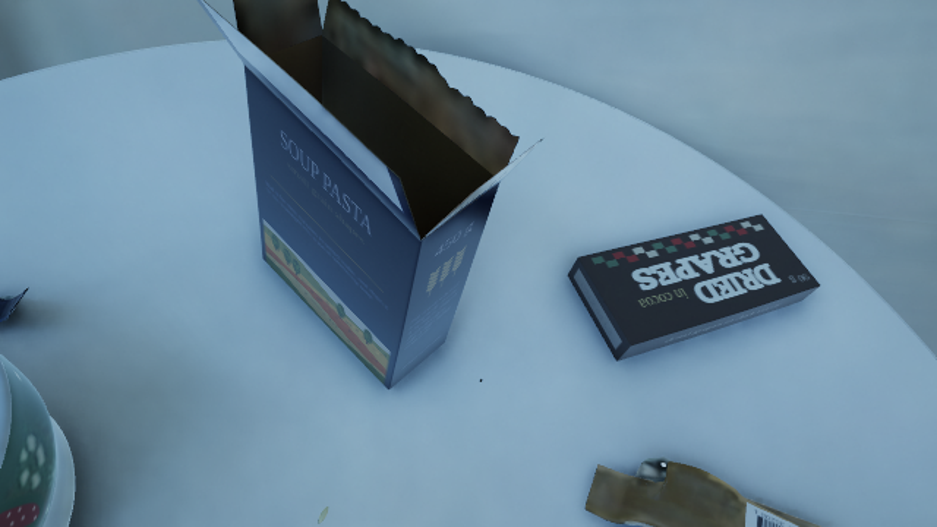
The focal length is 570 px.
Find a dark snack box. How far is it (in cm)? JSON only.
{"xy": [639, 308], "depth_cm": 33.2}
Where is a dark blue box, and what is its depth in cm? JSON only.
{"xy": [325, 142], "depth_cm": 20.7}
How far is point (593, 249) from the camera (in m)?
0.38
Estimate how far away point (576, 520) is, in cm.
27.5
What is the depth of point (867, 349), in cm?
37.4
